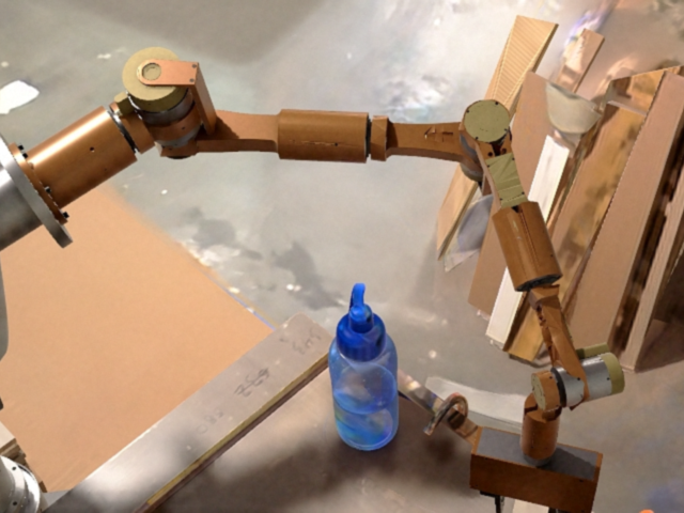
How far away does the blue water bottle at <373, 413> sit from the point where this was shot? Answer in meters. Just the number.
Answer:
1.53
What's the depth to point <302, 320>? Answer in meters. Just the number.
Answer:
1.76
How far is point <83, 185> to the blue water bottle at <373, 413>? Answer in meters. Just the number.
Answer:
0.50
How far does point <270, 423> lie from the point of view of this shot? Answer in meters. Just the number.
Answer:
1.65
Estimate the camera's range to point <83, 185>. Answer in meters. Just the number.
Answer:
1.35
